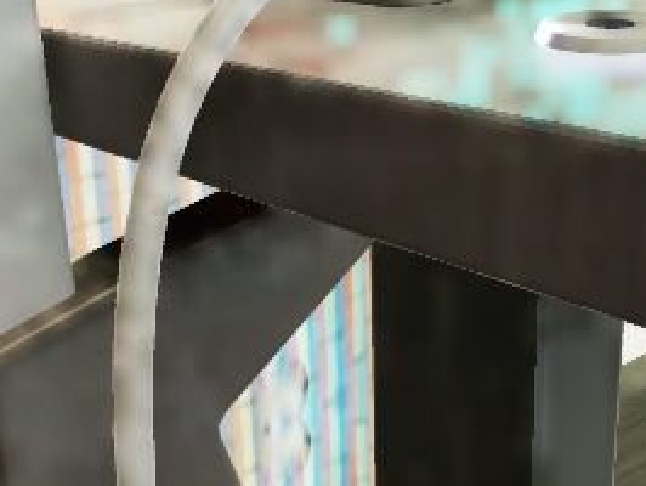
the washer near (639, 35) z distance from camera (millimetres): 141
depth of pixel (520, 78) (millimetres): 133
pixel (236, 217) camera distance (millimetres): 213
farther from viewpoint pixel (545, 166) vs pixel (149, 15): pixel (149, 15)
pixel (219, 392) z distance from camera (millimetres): 217
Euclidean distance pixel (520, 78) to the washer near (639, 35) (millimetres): 18
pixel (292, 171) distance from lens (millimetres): 146
